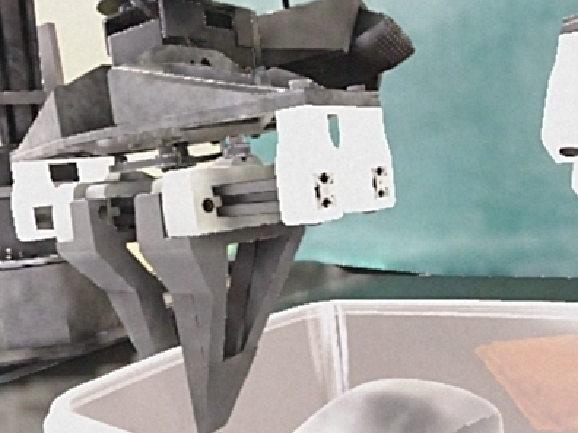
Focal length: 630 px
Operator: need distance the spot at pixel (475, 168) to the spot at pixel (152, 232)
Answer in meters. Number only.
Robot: 0.620
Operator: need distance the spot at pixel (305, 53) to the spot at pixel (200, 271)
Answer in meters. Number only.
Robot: 0.120
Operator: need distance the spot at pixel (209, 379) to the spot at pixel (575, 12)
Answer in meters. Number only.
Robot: 0.625
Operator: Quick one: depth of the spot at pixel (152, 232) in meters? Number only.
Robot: 0.199
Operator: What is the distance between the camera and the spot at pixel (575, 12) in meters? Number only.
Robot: 0.674
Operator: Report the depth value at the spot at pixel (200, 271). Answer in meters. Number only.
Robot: 0.196
